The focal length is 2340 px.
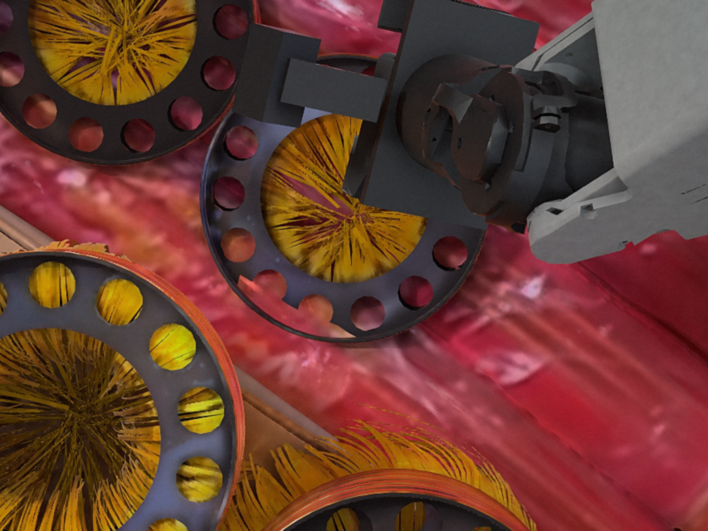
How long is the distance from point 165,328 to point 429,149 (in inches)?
5.51

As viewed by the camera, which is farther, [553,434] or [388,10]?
[553,434]

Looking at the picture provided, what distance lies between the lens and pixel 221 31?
135.6 centimetres

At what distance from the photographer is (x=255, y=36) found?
106.9 cm

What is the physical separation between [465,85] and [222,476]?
20.2 centimetres

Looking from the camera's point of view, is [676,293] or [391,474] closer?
[391,474]

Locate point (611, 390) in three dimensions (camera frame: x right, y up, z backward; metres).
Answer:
(0.148, -0.072, -1.348)

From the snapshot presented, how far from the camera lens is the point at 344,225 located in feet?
4.421

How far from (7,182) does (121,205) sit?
68mm

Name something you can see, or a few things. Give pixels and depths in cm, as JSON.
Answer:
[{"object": "black holed ring", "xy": [271, 257], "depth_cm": 134.8}]

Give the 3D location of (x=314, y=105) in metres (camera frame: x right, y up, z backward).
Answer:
(-0.018, 0.073, -1.066)

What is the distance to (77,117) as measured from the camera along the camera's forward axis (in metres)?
1.344

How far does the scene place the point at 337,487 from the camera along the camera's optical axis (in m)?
1.059

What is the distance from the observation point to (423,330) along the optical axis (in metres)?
1.361

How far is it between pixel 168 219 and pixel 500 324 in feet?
0.659

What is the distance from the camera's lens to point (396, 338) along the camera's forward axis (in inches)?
53.36

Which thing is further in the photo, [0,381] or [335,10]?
[335,10]

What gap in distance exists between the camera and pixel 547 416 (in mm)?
1359
